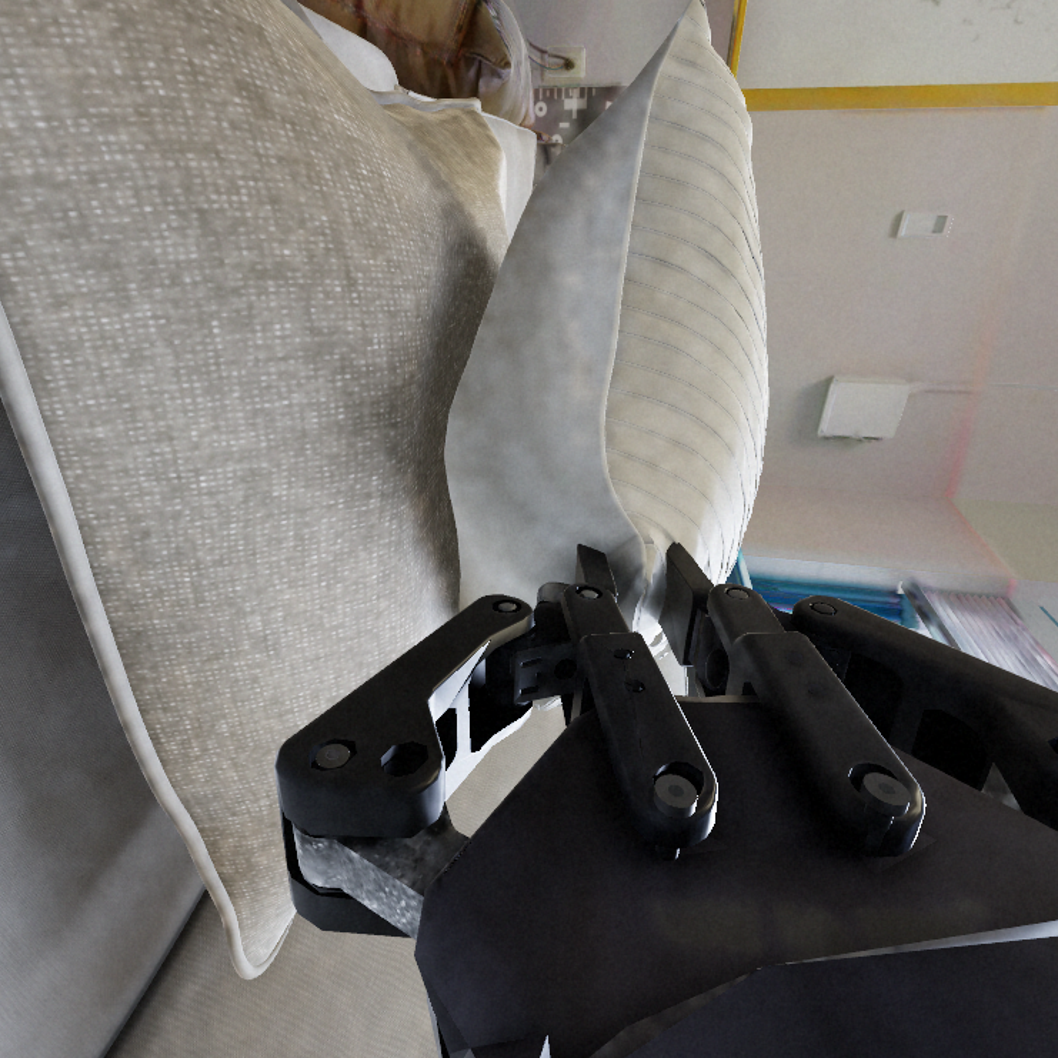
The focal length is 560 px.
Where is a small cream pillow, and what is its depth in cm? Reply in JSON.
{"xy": [606, 287], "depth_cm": 20.3}
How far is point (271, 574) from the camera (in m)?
0.21
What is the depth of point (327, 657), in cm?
24.8
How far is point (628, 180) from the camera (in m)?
0.22
